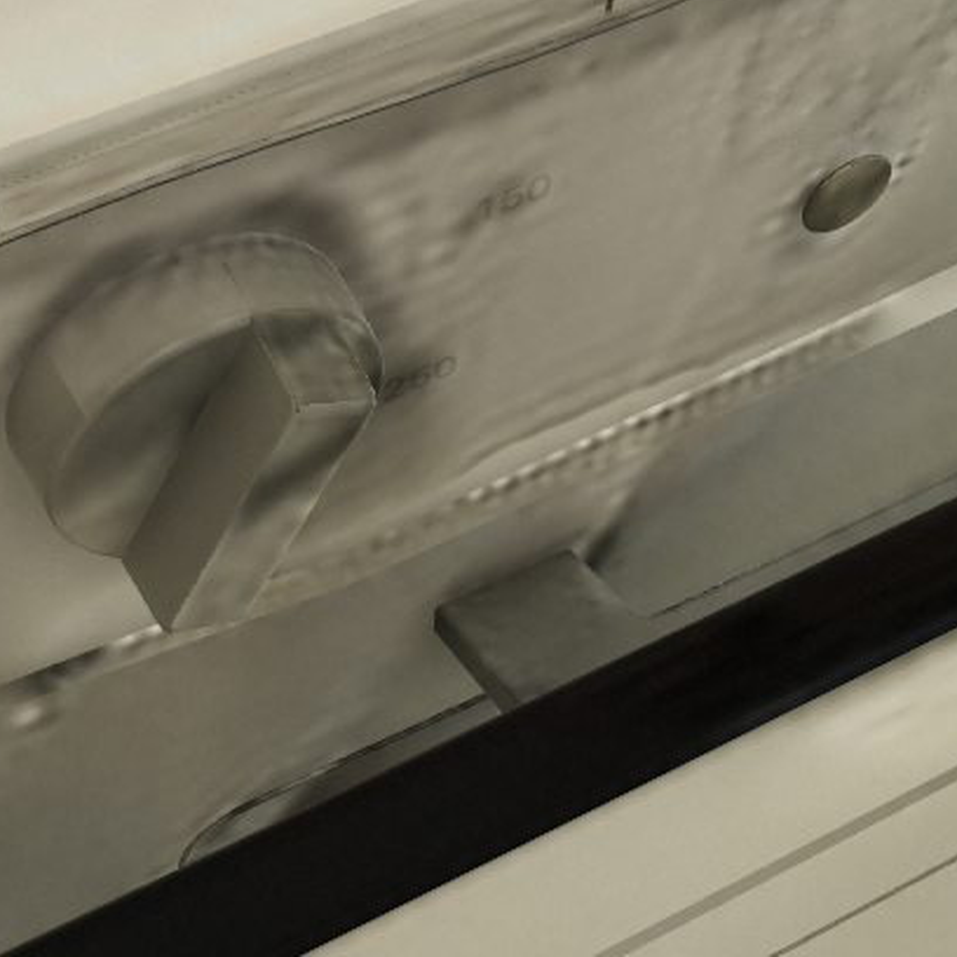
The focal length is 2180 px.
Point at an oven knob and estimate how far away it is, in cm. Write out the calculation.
Pixel: (186, 406)
Edges: (77, 547), (335, 270)
Size in pixels = √((335 - 77)² + (547 - 270)²) = 379 px
Real size ≈ 3.8 cm
Depth = focal length × real size / size in pixels = 2180 × 3.8 / 379 = 21.9 cm
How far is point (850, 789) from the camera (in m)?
0.118
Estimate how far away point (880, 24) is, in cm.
23.8
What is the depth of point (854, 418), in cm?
30.0
